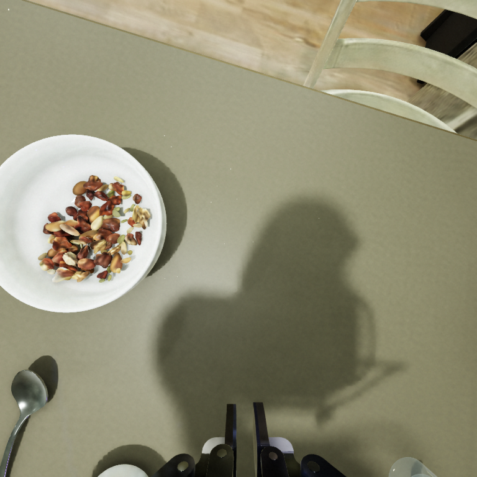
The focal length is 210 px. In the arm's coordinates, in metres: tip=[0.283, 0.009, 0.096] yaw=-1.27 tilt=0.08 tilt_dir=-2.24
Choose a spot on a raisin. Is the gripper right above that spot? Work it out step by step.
Raisin: at (102, 258)
Going straight down, the gripper lands at: (238, 345)
Gap right in the picture ≈ -0.150 m
Gap up in the picture ≈ 0.108 m
Picture right, in the arm's axes = (cos(yaw), sin(yaw)) = (cos(-1.27), sin(-1.27)) = (0.296, -0.955)
Picture up, in the arm's axes = (-sin(yaw), cos(yaw)) = (0.955, 0.296)
Move = gap right × picture right + gap up × picture up = -0.150 × (0.296, -0.955) + 0.108 × (0.955, 0.296) = (0.059, 0.175) m
New position = tip + move = (0.283, 0.009) + (0.059, 0.175) = (0.342, 0.184) m
Distance to move = √(0.059² + 0.175²) = 0.185 m
Lined up (within 0.02 m)? 0.185 ≥ 0.02, so no
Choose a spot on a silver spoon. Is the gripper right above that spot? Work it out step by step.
Silver spoon: at (22, 389)
Going straight down, the gripper lands at: (238, 345)
Gap right in the picture ≈ -0.246 m
Gap up in the picture ≈ -0.041 m
Picture right, in the arm's axes = (cos(yaw), sin(yaw)) = (cos(-1.27), sin(-1.27)) = (0.296, -0.955)
Picture up, in the arm's axes = (-sin(yaw), cos(yaw)) = (0.955, 0.296)
Move = gap right × picture right + gap up × picture up = -0.246 × (0.296, -0.955) + (-0.041) × (0.955, 0.296) = (-0.112, 0.223) m
New position = tip + move = (0.283, 0.009) + (-0.112, 0.223) = (0.171, 0.232) m
Distance to move = √((-0.112)² + 0.223²) = 0.250 m
Lined up (within 0.02 m)? 0.250 ≥ 0.02, so no
